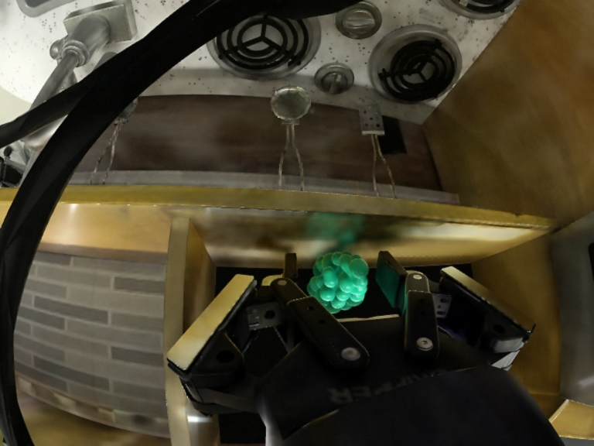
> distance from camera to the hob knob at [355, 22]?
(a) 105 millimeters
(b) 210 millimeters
(b) 210 millimeters
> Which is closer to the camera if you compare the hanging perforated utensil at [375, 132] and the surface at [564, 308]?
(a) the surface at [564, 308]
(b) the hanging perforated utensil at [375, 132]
(a) the surface at [564, 308]
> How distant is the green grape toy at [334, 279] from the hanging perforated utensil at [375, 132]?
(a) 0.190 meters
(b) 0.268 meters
(a) 0.190 meters
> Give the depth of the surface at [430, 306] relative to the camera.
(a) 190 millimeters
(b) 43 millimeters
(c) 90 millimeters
(c) 90 millimeters
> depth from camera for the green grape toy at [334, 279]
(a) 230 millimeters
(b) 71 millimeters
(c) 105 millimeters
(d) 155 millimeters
(d) 155 millimeters
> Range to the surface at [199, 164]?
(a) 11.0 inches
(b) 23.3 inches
(a) 11.0 inches
